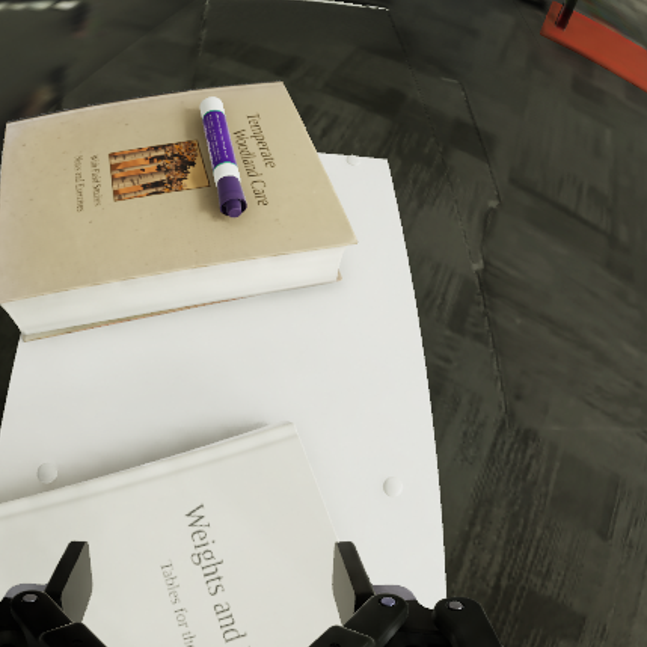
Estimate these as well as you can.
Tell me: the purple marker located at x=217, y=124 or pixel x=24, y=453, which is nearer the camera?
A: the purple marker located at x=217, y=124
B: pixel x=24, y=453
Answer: B: pixel x=24, y=453
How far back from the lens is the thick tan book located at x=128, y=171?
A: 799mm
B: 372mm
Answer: B: 372mm
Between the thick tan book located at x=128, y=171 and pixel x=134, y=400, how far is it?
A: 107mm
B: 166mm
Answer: B: 166mm
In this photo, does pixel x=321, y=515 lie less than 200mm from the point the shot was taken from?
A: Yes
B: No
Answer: B: No
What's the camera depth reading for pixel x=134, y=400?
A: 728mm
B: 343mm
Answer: B: 343mm
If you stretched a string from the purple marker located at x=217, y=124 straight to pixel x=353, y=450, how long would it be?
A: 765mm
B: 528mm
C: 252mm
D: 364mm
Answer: C: 252mm
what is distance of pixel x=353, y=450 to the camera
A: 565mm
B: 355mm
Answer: B: 355mm
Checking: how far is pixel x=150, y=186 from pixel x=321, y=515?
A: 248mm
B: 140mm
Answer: A: 248mm
